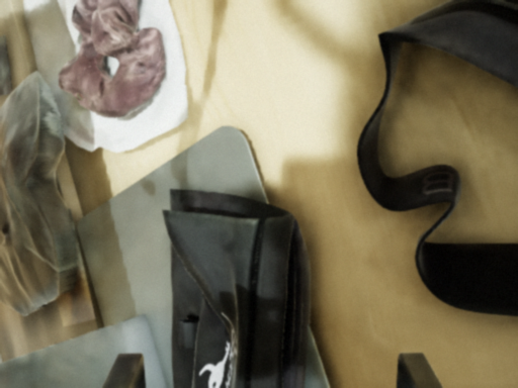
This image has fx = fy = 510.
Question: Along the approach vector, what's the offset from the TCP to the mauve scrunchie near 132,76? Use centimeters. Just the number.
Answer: 18.8

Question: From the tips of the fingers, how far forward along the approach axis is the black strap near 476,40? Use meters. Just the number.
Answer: 0.039

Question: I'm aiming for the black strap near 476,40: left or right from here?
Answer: right

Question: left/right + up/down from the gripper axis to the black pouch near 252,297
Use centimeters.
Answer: left 0.7, then down 1.5

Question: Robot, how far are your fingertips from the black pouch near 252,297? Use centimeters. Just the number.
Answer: 8.6

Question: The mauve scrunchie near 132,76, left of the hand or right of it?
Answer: left

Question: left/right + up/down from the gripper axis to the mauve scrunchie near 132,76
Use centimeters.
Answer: left 8.4, then up 8.9

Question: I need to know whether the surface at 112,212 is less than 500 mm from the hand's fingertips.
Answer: Yes

